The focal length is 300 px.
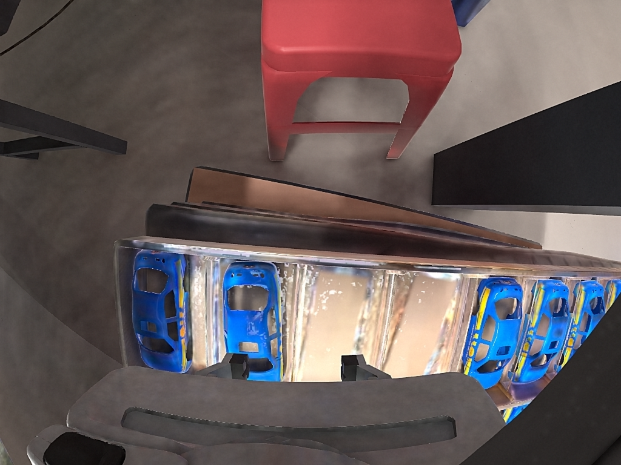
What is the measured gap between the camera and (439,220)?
0.447 m

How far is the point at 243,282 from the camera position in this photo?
23.7 cm

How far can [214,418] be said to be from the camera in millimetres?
107

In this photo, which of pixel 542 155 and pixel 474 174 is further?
pixel 474 174

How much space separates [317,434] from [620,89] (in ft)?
1.365

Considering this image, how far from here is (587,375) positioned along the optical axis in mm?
12

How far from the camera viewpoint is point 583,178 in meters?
0.255

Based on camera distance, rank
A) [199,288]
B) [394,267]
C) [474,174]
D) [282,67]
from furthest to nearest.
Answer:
1. [474,174]
2. [282,67]
3. [199,288]
4. [394,267]

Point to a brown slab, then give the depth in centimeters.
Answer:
(276,180), 44.1 centimeters

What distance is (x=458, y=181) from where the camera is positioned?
61.2 cm

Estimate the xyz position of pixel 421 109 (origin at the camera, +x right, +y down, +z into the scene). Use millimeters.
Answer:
(180, -199, 441)

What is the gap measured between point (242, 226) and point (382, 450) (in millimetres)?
216

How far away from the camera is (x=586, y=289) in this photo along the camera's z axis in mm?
250

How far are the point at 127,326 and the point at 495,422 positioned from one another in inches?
11.22

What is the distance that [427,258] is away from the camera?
263 mm

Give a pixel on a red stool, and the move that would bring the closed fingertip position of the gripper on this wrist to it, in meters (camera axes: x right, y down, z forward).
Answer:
[342, 51], offset (0.046, -0.290, 0.098)

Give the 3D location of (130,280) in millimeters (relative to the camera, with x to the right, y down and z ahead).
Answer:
(-165, 44, 241)

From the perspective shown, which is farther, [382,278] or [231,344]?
[382,278]

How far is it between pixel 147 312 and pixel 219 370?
0.105 metres
